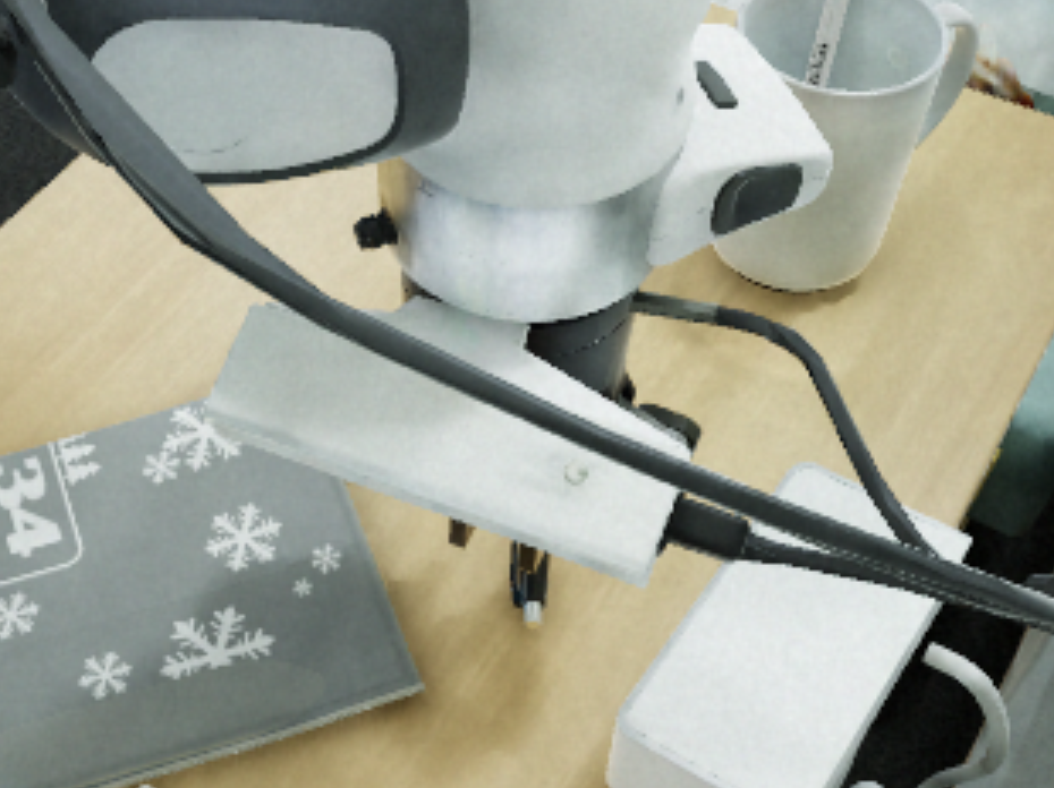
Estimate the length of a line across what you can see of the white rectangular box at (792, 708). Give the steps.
Physical span: about 7.4 cm
Edges: (670, 641), (859, 745)
Span in the image = sqrt((859 - 670)^2 + (745 - 641)^2) = 216 px
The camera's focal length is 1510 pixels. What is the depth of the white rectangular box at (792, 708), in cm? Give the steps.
Distance = focal length * physical span / span in the image = 1510 * 7.4 / 216 = 51.7 cm
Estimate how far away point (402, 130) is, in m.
0.353
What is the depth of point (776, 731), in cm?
49.8
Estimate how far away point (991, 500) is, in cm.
118.5
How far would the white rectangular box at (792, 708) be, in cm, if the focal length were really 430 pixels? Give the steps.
Distance = focal length * physical span / span in the image = 430 * 7.4 / 216 = 14.7 cm
